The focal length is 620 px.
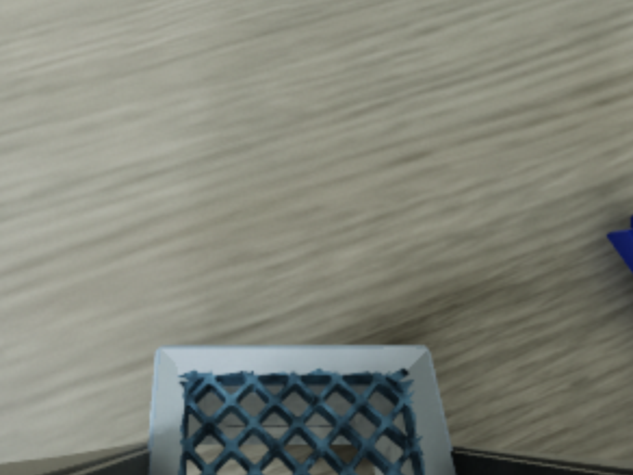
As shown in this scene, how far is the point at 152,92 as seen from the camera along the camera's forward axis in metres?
0.135

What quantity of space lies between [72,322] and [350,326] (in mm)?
60

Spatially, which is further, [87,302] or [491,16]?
[491,16]

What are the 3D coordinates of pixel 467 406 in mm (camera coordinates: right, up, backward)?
(31, -35, -143)

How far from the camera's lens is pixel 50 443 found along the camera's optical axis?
12.6 centimetres

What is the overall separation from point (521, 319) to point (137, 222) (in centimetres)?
8.7

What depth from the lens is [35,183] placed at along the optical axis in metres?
0.129

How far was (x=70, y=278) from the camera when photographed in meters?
0.129

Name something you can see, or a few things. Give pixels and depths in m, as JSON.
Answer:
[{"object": "white crate", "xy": [347, 387], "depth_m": 0.088}]

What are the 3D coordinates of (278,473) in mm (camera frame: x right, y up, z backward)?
(-9, -48, -134)

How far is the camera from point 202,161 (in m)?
0.136

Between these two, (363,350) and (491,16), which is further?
(491,16)

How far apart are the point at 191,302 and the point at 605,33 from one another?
118 mm

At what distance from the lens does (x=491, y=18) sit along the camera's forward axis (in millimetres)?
152

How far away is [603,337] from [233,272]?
3.25 inches

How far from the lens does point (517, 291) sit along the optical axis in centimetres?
14.7

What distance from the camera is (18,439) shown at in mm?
124
